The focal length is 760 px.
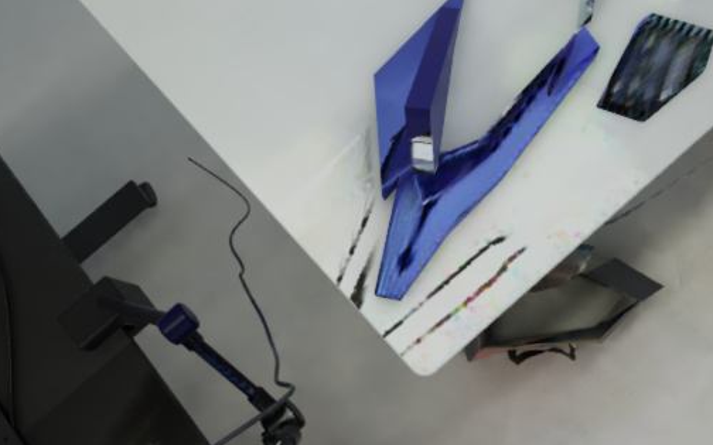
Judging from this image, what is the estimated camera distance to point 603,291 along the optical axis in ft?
4.142

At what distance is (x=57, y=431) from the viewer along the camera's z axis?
0.859 metres

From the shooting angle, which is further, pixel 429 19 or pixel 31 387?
pixel 31 387

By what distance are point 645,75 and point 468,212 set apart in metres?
0.225

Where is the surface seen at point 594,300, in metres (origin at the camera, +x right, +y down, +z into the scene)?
(0.399, 0.130, 1.265)

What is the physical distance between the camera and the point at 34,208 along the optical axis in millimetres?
921

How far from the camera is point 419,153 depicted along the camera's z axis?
26.17 inches

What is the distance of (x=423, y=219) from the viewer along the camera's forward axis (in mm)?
743

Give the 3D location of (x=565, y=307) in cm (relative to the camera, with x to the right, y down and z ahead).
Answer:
(35.2, 14.3, 127.8)

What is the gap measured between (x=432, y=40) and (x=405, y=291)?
24.2cm

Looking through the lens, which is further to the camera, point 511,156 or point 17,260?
point 17,260

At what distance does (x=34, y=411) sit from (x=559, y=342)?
2.551 feet

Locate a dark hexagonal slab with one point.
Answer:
(645, 81)

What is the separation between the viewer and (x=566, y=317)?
4.213 ft

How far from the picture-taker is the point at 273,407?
1.645ft

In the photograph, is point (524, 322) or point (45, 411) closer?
point (45, 411)

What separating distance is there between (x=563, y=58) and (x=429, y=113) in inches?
7.94

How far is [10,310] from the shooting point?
89.7 centimetres
